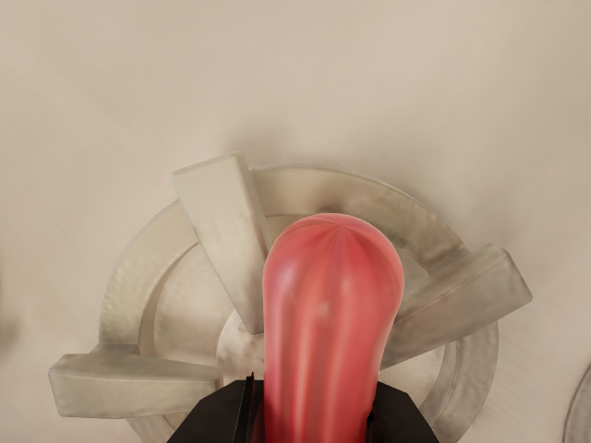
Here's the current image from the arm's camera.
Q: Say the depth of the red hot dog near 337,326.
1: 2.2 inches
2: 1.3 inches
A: 1
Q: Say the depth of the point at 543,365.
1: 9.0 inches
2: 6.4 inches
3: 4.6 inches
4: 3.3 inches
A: 3
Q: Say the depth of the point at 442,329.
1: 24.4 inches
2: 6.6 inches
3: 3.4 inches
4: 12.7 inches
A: 3
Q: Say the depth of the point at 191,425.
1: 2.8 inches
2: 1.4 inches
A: 1
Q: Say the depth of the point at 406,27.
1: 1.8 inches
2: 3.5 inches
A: 2
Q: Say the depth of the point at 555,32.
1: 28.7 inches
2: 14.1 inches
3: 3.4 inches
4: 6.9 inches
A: 3
